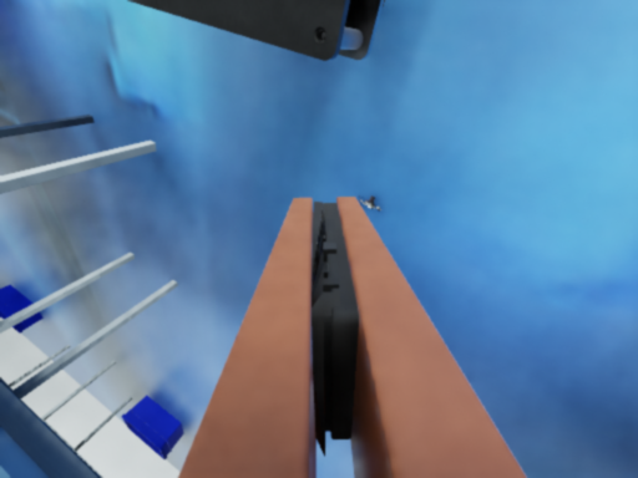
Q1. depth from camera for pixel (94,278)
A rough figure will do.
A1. about 57 inches

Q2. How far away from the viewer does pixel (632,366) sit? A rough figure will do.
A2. about 26 inches

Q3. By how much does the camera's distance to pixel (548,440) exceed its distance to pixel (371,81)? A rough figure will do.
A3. about 10 inches

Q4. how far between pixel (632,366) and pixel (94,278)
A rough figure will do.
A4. about 80 inches

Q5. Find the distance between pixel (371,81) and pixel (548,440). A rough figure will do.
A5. about 45 inches

